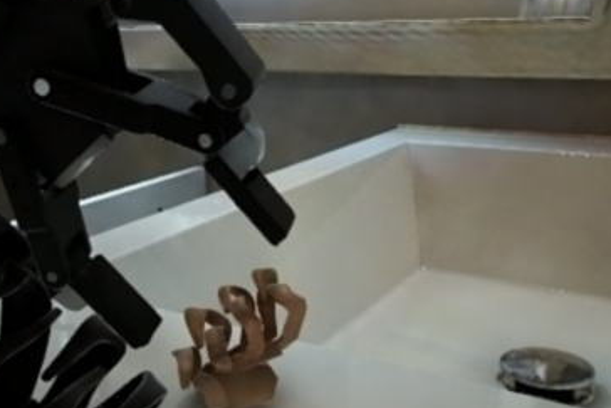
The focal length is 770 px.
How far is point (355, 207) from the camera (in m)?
0.740
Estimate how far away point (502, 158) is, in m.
0.813
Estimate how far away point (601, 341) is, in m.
0.643
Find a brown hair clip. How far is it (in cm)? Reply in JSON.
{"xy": [242, 385], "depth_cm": 29.7}
